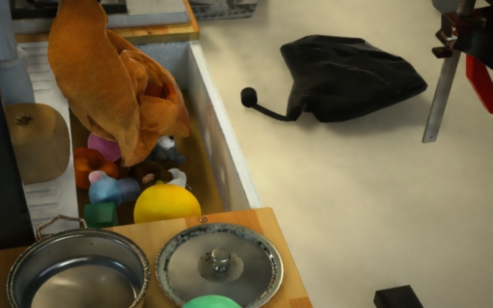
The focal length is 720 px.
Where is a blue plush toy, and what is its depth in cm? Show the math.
Position in the image: (129, 191)
Opposite edges: (90, 186), (139, 194)
Apparent span = sqrt((139 - 90)^2 + (194 - 186)^2) = 50 px
Actual span: about 5.0 cm
Depth = focal length * actual span / apparent span = 720 * 5.0 / 50 = 72.0 cm
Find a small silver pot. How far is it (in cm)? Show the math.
Position in the image: (70, 258)
Opposite edges: (15, 261), (148, 261)
Apparent span = 148 - 15 = 133 px
Actual span: about 9.6 cm
Depth = focal length * actual span / apparent span = 720 * 9.6 / 133 = 52.0 cm
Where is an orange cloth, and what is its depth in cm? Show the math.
Position in the image: (97, 71)
Opposite edges: (54, 19), (159, 135)
Apparent span = sqrt((159 - 54)^2 + (135 - 19)^2) = 156 px
Actual span: about 17.1 cm
Depth = focal length * actual span / apparent span = 720 * 17.1 / 156 = 78.9 cm
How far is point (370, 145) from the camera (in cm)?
168.2
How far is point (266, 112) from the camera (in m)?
1.748
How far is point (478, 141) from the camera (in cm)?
171.7
